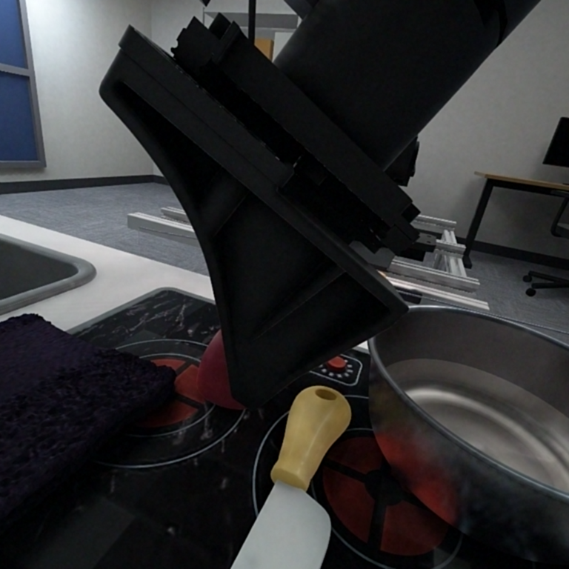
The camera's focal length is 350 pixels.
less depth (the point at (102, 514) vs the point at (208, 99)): point at (208, 99)
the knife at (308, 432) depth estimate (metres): 0.143
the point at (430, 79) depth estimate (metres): 0.106
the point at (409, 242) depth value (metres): 0.112
